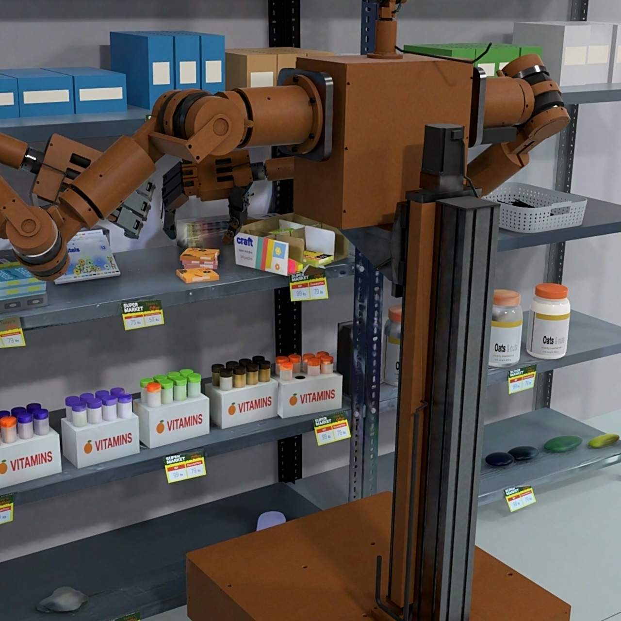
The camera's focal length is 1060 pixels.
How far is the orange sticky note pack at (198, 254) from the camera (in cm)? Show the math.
Physical size ≈ 8.5 cm
Opposite edges: (182, 254), (217, 255)
Size in the image = sqrt((217 - 182)^2 + (255 - 254)^2) = 35 px
Distance = focal length * physical size / size in the image = 1060 * 8.5 / 35 = 257.4 cm
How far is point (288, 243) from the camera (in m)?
2.459
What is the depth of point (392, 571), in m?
2.089
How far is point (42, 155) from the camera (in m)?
1.900
